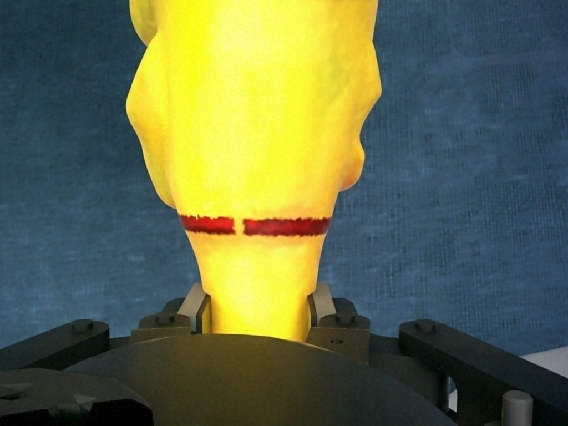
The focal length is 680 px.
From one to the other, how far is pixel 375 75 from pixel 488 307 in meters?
0.202

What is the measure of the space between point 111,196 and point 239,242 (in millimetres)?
200

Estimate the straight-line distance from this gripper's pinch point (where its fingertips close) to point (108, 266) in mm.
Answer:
178

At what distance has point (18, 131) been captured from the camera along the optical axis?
0.368 meters

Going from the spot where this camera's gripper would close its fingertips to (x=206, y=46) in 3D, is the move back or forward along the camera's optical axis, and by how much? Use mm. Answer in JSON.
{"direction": "back", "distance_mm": 31}

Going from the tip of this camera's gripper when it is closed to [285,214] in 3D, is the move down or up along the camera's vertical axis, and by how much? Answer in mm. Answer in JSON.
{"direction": "up", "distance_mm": 32}

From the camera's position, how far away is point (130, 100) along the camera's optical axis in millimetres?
191

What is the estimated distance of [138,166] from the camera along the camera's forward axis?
1.193ft

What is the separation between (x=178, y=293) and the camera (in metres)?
0.355

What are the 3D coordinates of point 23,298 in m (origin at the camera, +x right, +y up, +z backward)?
(-0.136, -0.045, -0.356)

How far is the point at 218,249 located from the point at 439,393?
6.8 centimetres

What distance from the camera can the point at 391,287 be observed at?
353 mm

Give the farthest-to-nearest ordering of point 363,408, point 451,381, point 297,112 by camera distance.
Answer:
point 451,381, point 297,112, point 363,408

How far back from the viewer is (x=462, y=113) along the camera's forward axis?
1.195 ft

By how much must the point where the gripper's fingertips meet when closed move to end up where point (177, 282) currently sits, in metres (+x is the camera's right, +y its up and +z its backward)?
(-0.049, -0.004, -0.154)

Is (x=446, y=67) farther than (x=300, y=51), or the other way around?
(x=446, y=67)

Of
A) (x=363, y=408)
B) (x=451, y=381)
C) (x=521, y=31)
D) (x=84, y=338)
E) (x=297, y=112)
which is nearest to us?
(x=363, y=408)

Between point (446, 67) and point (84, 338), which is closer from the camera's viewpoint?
point (84, 338)

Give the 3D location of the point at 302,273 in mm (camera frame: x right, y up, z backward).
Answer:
(5, -17, -186)

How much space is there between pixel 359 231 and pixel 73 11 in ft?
0.650

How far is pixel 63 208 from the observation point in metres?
0.362

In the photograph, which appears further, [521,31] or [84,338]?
[521,31]

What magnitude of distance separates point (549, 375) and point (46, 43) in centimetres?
32.9

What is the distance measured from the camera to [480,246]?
0.355m

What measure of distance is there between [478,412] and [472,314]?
0.227m

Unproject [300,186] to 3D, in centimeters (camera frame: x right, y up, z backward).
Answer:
(0.4, 0.7, -17.7)

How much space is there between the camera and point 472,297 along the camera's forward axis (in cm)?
35.2
